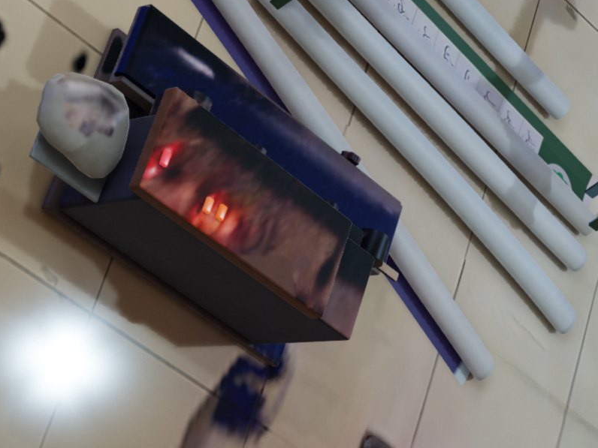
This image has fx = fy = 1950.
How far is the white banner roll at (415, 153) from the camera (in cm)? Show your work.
True span ≈ 5.8 cm
Endpoints: (407, 160), (429, 141)
Apparent span = √((429 − 407)² + (160 − 141)²) = 29 px
Depth = focal length × true span / apparent span = 1950 × 5.8 / 29 = 390.0 cm
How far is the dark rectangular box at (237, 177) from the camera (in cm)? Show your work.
True span ≈ 38.4 cm
Endpoints: (157, 288), (286, 111)
Apparent span = √((286 − 157)² + (288 − 111)²) = 219 px
Depth = focal length × true span / apparent span = 1950 × 38.4 / 219 = 341.9 cm
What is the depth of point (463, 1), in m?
3.953
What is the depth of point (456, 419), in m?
3.825
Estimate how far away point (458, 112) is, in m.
3.957
